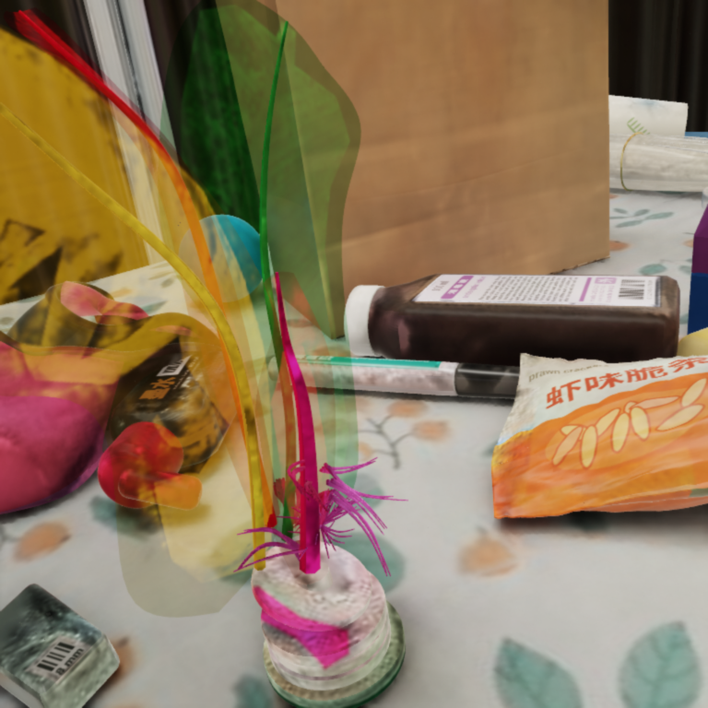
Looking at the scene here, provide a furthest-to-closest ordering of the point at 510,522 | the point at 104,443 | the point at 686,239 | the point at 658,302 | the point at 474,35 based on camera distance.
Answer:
the point at 686,239
the point at 474,35
the point at 104,443
the point at 658,302
the point at 510,522

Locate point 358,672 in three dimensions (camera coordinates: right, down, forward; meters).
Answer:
(0.001, 0.084, 0.183)

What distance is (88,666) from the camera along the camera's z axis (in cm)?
19.8

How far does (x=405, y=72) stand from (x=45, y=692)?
0.328 metres

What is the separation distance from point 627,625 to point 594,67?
0.351 metres

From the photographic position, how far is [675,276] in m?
0.434

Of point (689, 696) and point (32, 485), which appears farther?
point (32, 485)

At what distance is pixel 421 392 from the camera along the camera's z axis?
331 millimetres

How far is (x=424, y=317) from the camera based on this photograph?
33.1 cm

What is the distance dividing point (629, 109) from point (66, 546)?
70.4 centimetres

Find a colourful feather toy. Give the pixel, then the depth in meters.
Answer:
[117,308], 0.124 meters

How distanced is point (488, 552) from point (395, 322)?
139 mm

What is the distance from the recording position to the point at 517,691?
18.2cm

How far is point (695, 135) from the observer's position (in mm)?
835

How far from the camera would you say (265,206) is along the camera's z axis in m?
0.170

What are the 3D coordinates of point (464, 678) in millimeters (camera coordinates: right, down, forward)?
(30, 89, 188)

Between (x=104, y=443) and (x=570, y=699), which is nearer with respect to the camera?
(x=570, y=699)

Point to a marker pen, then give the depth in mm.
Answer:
(370,373), 337 mm

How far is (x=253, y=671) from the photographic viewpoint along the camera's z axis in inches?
7.86
